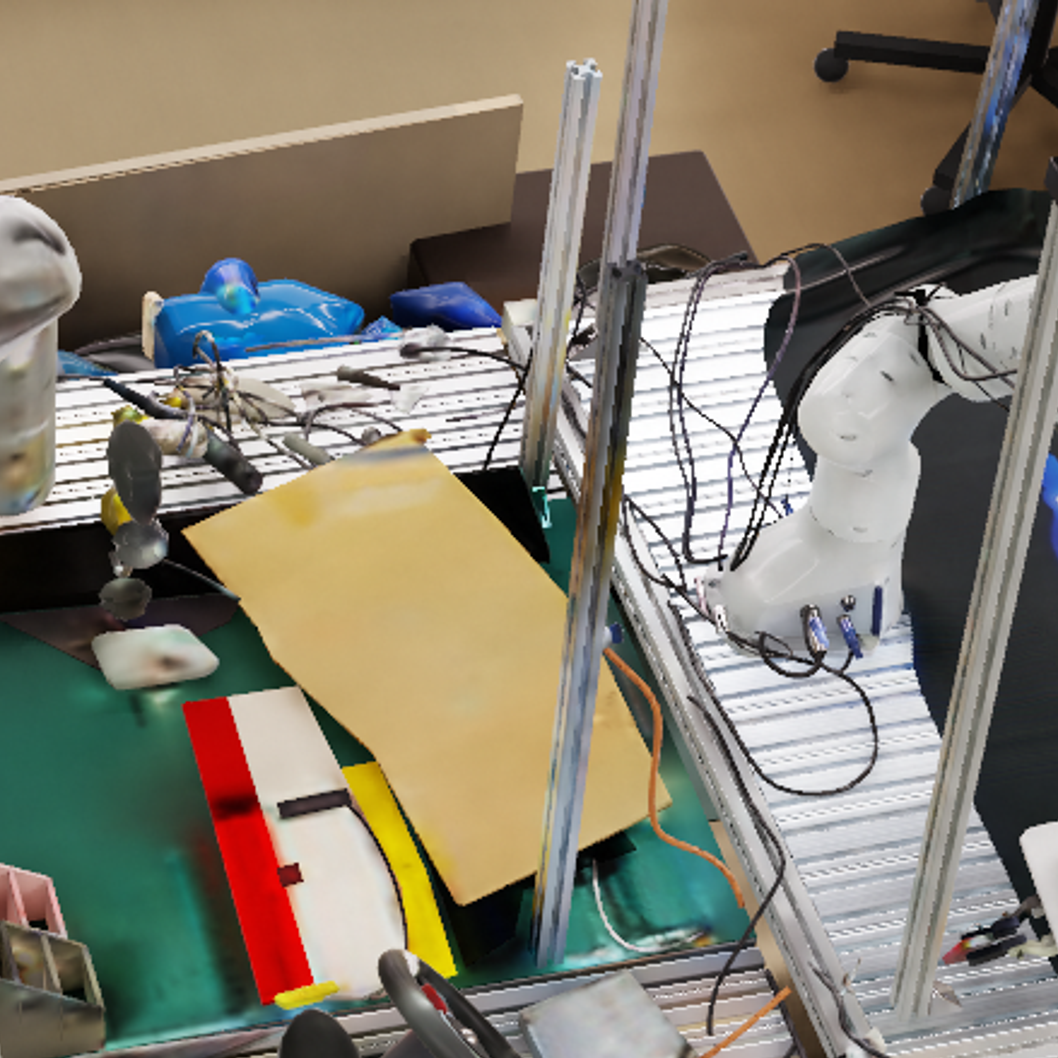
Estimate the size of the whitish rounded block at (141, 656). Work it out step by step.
True size ≈ 11.8 cm
Opposite edges: (98, 663), (206, 648)
Size in pixels = √((206 − 98)² + (663 − 648)²) = 109 px
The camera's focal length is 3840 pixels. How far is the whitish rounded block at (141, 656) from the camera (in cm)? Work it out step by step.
Depth = focal length × true size / size in pixels = 3840 × 11.8 / 109 = 415.7 cm
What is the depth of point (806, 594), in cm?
416.8
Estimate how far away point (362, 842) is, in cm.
403.1
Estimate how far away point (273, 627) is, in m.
4.183
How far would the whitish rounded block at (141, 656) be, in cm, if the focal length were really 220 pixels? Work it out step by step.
Depth = focal length × true size / size in pixels = 220 × 11.8 / 109 = 23.8 cm
